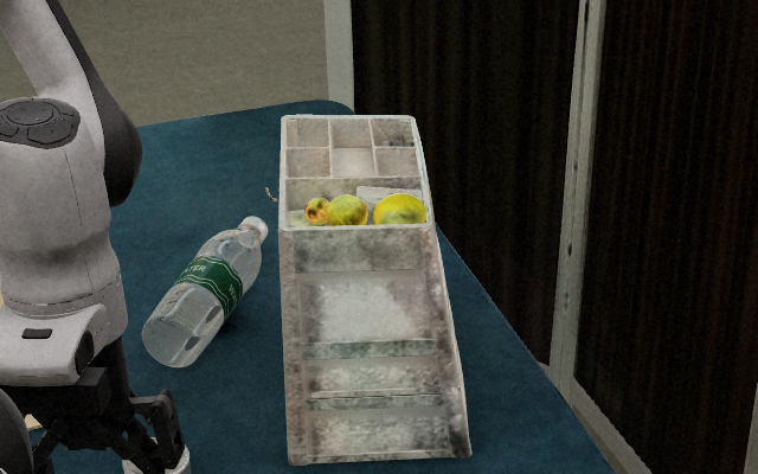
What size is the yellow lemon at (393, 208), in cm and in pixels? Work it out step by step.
Real size ≈ 4.1 cm
Opposite edges: (374, 209), (424, 207)
Size in pixels = √((424 - 374)² + (209 - 207)²) = 50 px
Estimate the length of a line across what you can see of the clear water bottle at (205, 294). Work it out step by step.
Real size ≈ 6.4 cm
Opposite edges: (180, 275), (230, 313)
Size in pixels = √((230 - 180)² + (313 - 275)²) = 63 px
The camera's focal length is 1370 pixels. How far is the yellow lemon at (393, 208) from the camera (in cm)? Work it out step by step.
Depth = focal length · real size / size in pixels = 1370 · 4.1 / 50 = 112.3 cm
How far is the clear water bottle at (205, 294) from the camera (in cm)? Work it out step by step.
Depth = focal length · real size / size in pixels = 1370 · 6.4 / 63 = 139.2 cm
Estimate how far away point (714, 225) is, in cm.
183.5
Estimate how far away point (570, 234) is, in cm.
223.8
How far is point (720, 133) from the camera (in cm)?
177.3
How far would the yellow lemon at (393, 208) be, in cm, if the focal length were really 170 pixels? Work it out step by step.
Depth = focal length · real size / size in pixels = 170 · 4.1 / 50 = 13.9 cm
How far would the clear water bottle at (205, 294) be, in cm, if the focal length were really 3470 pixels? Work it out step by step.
Depth = focal length · real size / size in pixels = 3470 · 6.4 / 63 = 352.5 cm
